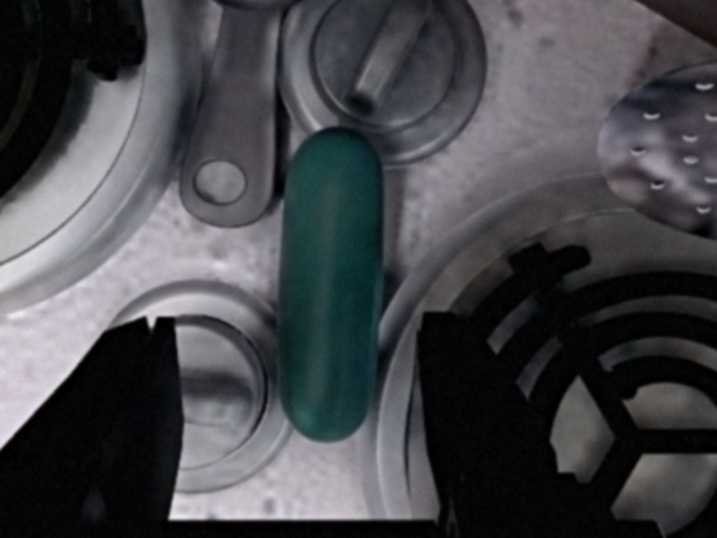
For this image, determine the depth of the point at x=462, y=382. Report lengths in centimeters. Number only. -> 10
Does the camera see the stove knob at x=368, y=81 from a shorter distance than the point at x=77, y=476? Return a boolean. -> False
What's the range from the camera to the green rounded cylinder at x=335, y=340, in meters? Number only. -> 0.14
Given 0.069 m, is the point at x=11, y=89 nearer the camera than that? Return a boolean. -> False
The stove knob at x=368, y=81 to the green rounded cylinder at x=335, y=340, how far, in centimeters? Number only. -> 6
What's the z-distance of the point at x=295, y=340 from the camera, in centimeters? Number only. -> 14
